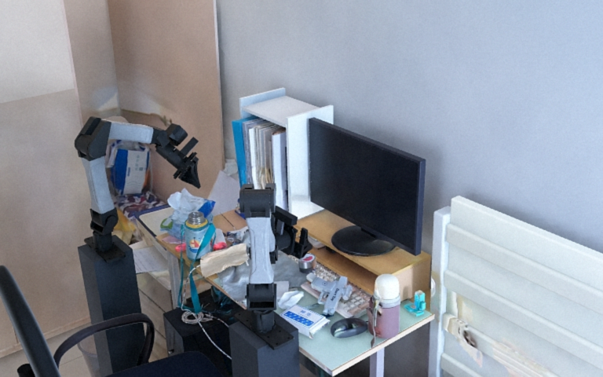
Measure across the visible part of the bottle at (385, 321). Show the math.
Actual size: about 9.1 cm
Endpoints: (368, 321), (399, 322)
Size in pixels = sqrt((399 - 368)^2 + (322 - 321)^2) = 31 px
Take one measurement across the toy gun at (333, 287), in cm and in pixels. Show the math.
Actual size: about 9.4 cm
Endpoints: (320, 294), (347, 281)
Size in pixels = sqrt((347 - 320)^2 + (294 - 281)^2) = 30 px
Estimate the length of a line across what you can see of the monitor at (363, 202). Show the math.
Actual size: about 37.4 cm
Endpoints: (361, 256), (367, 137)
Size in pixels = sqrt((367 - 361)^2 + (256 - 137)^2) = 119 px
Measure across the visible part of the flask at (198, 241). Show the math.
Actual size: about 17.3 cm
Endpoints: (198, 211), (198, 261)
Size in pixels = 261 - 211 = 50 px
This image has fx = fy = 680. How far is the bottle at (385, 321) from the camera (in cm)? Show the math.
Depth = focal length * actual size / size in pixels = 680 * 9.1 / 31 = 199.6 cm
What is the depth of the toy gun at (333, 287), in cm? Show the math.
Depth = focal length * actual size / size in pixels = 680 * 9.4 / 30 = 213.1 cm
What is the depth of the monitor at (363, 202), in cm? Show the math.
Depth = focal length * actual size / size in pixels = 680 * 37.4 / 119 = 213.7 cm
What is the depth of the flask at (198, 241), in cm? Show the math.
Depth = focal length * actual size / size in pixels = 680 * 17.3 / 50 = 235.3 cm
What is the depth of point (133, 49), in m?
3.350
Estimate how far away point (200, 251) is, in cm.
232.4
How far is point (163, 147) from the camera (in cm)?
237.4
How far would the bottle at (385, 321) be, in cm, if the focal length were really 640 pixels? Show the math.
Depth = focal length * actual size / size in pixels = 640 * 9.1 / 31 = 187.9 cm
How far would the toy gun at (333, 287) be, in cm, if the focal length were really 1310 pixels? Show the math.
Depth = focal length * actual size / size in pixels = 1310 * 9.4 / 30 = 410.5 cm
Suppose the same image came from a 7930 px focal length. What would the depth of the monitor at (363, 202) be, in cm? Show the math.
Depth = focal length * actual size / size in pixels = 7930 * 37.4 / 119 = 2492.3 cm
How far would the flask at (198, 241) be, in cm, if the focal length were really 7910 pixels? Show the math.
Depth = focal length * actual size / size in pixels = 7910 * 17.3 / 50 = 2736.9 cm
